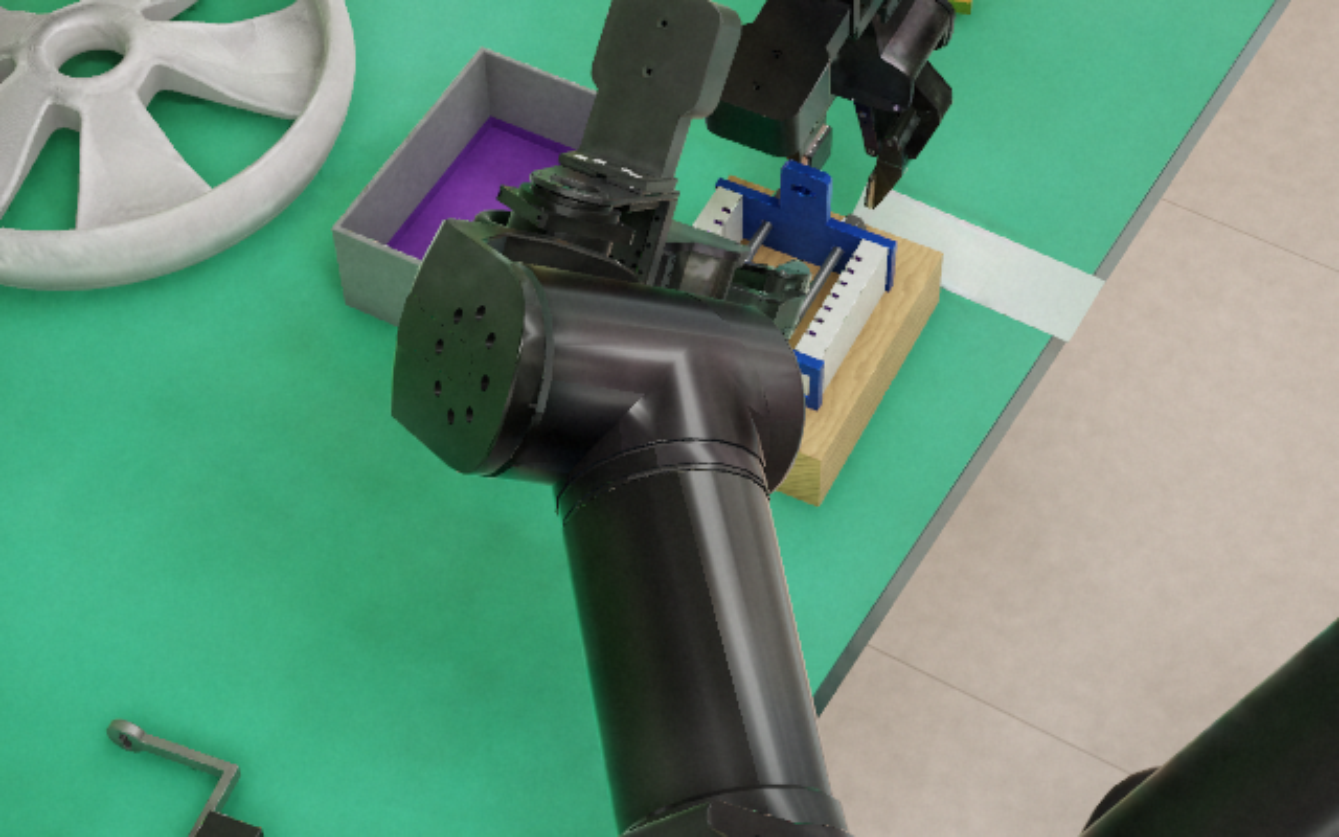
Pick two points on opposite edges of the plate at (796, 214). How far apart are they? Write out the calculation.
Real span ≈ 10.0 cm
Opposite edges: (717, 180), (897, 246)
Span in pixels = √((897 - 717)² + (246 - 180)²) = 192 px
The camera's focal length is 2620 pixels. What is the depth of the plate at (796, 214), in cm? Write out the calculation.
Distance = focal length · real span / span in pixels = 2620 · 10.0 / 192 = 136.5 cm
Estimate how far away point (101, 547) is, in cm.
130.9
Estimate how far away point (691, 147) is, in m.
1.467
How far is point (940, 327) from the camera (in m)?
1.385
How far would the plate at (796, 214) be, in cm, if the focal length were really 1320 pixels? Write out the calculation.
Distance = focal length · real span / span in pixels = 1320 · 10.0 / 192 = 68.8 cm
